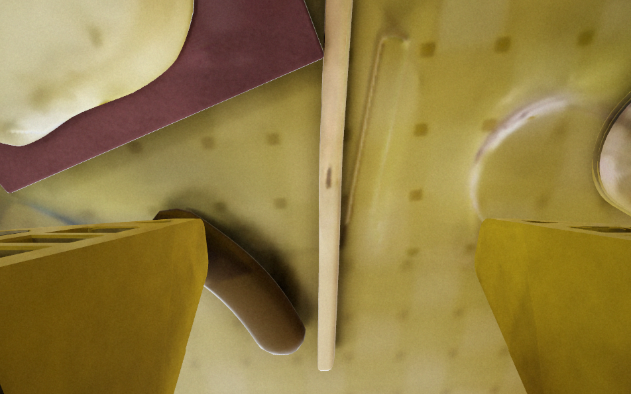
closest between the wooden stick @ (x=336, y=69) and the brown handle @ (x=269, y=312) = wooden stick
depth excess of the point at (x=121, y=128) over the point at (x=114, y=281) (mm) = 48
deeper of the point at (x=578, y=235) and the point at (x=342, y=47) = point at (x=342, y=47)
camera range to the point at (x=107, y=263) (mm) = 51
depth to the point at (x=42, y=146) (mm) = 103
